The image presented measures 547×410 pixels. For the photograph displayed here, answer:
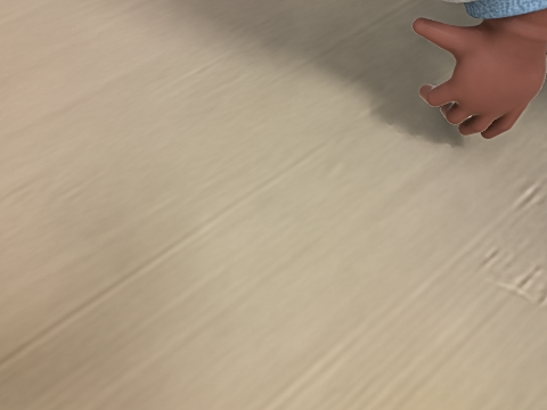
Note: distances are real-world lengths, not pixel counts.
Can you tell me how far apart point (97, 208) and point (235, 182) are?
5.5cm

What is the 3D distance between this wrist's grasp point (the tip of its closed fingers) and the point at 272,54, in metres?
0.25

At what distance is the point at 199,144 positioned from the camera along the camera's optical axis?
332mm

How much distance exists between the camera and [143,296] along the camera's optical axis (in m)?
0.28

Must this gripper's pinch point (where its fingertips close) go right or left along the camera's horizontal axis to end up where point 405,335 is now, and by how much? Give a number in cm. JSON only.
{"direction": "right", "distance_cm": 5.3}

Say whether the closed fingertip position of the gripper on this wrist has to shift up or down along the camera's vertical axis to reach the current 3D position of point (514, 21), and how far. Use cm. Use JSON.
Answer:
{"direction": "up", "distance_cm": 2.7}

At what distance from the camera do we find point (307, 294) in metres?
0.28

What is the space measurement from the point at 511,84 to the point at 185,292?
14.1cm

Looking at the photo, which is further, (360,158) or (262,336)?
(360,158)

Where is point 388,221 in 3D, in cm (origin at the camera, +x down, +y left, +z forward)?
(0.6, -4.4, 31.1)

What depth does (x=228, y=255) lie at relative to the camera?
11.56 inches

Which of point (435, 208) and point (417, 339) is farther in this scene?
point (435, 208)

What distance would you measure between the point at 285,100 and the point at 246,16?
0.06 meters

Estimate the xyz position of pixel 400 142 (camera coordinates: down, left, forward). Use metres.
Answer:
(-0.026, -0.054, 0.342)

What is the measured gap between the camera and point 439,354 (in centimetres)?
27.3

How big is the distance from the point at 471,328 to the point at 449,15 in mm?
189

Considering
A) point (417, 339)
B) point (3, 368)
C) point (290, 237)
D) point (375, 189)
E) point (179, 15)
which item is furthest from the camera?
point (179, 15)

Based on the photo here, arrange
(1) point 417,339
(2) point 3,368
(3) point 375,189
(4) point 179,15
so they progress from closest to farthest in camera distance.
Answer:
1. (2) point 3,368
2. (1) point 417,339
3. (3) point 375,189
4. (4) point 179,15

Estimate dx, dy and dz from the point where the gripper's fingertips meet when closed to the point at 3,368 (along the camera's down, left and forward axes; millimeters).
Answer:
(90, 78, 132)

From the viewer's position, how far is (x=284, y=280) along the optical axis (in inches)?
11.35

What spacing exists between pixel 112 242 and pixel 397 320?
0.11 m

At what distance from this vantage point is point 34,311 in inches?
10.66

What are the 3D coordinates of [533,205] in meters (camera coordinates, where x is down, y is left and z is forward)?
(0.000, -0.104, 0.324)

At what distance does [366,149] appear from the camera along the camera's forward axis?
33.7 centimetres

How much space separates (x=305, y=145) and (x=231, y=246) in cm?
6.3

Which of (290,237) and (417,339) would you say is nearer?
(417,339)

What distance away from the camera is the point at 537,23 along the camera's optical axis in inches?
11.20
